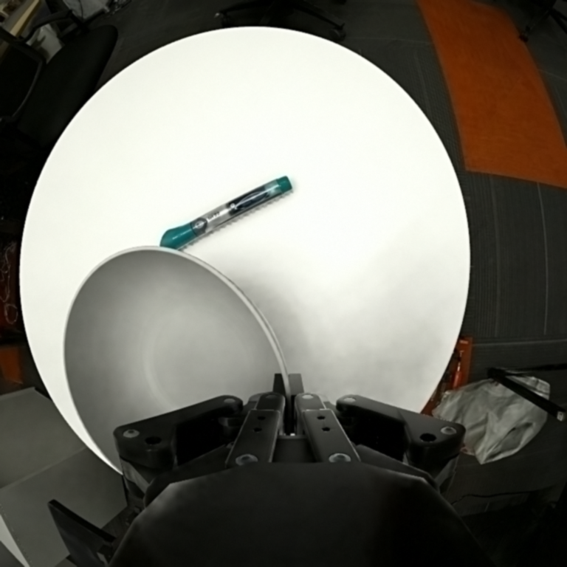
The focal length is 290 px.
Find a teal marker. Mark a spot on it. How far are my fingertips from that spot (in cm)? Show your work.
Where the fingertips would meet: pixel (287, 389), depth ~ 17.0 cm
Teal marker: pixel (230, 209), depth ~ 24.4 cm
Forward = object depth - fingertip depth = 24.4 - 17.0 = 7.4 cm
Right of the fingertips ~ -4.8 cm
Down from the fingertips ~ -12.9 cm
Total distance = sqrt(forward**2 + right**2 + down**2) = sqrt(7.4**2 + (-4.8)**2 + (-12.9)**2) = 15.6 cm
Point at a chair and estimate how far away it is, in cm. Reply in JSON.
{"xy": [277, 7], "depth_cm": 87.9}
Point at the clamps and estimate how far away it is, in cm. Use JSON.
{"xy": [447, 376], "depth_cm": 84.8}
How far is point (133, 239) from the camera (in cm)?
28.3
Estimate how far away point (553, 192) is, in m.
0.79
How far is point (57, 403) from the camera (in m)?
0.31
